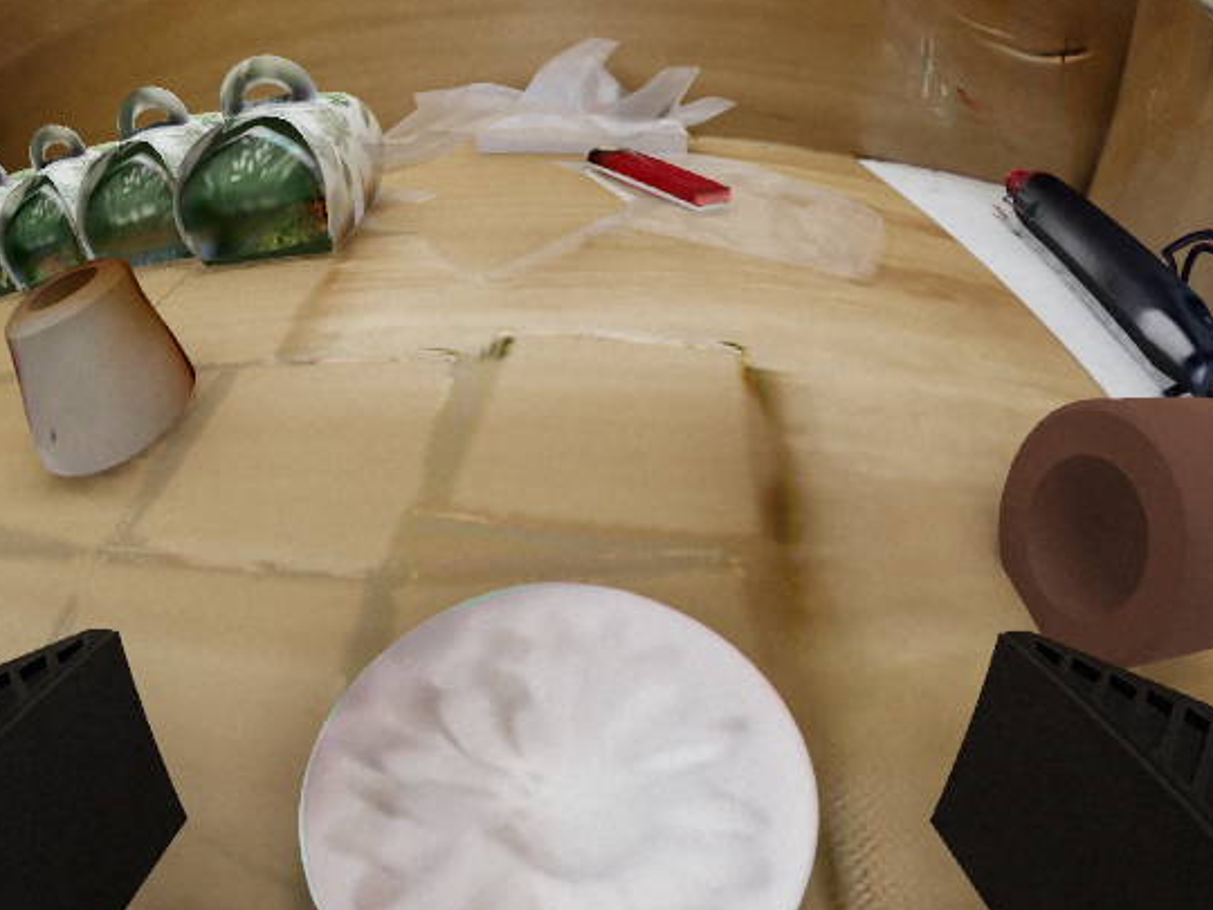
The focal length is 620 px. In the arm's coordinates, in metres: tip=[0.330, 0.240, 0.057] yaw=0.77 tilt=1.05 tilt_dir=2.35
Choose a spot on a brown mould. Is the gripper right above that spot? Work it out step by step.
Brown mould: pixel (1122, 499)
Where the gripper would land: (558, 713)
Error right in the picture: about 0.115 m
Error up in the picture: about 0.028 m
Picture right, in the arm's axes = (cos(yaw), sin(yaw)) = (cos(0.77), sin(0.77)) = (0.718, 0.696)
Picture up, in the arm's axes = (-sin(yaw), cos(yaw)) = (-0.696, 0.718)
Move = error right * picture right + error up * picture up = 0.115 * (0.718, 0.696) + 0.028 * (-0.696, 0.718) = (0.063, 0.100) m
Target = tip + move = (0.330, 0.240) + (0.063, 0.100) = (0.393, 0.340) m
Distance to move = sqrt(0.063^2 + 0.100^2) = 0.118 m
Lined up (within 0.02 m)? 0.118 >= 0.02, so no
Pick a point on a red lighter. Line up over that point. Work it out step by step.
Red lighter: pixel (690, 192)
Where the gripper would land: (558, 713)
Error right in the picture: about 0.053 m
Error up in the picture: about 0.216 m
Picture right, in the arm's axes = (cos(yaw), sin(yaw)) = (cos(0.77), sin(0.77)) = (0.718, 0.696)
Picture up, in the arm's axes = (-sin(yaw), cos(yaw)) = (-0.696, 0.718)
Move = error right * picture right + error up * picture up = 0.053 * (0.718, 0.696) + 0.216 * (-0.696, 0.718) = (-0.112, 0.192) m
Target = tip + move = (0.330, 0.240) + (-0.112, 0.192) = (0.218, 0.432) m
Distance to move = sqrt((-0.112)^2 + 0.192^2) = 0.222 m
Already lined up (within 0.02 m)? 0.222 >= 0.02, so no
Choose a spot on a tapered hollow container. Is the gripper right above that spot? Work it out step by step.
Tapered hollow container: pixel (81, 374)
Where the gripper would land: (558, 713)
Error right in the picture: about -0.114 m
Error up in the picture: about 0.066 m
Picture right, in the arm's axes = (cos(yaw), sin(yaw)) = (cos(0.77), sin(0.77)) = (0.718, 0.696)
Picture up, in the arm's axes = (-sin(yaw), cos(yaw)) = (-0.696, 0.718)
Move = error right * picture right + error up * picture up = -0.114 * (0.718, 0.696) + 0.066 * (-0.696, 0.718) = (-0.128, -0.032) m
Target = tip + move = (0.330, 0.240) + (-0.128, -0.032) = (0.202, 0.208) m
Distance to move = sqrt((-0.128)^2 + (-0.032)^2) = 0.132 m
Lined up (within 0.02 m)? 0.132 >= 0.02, so no
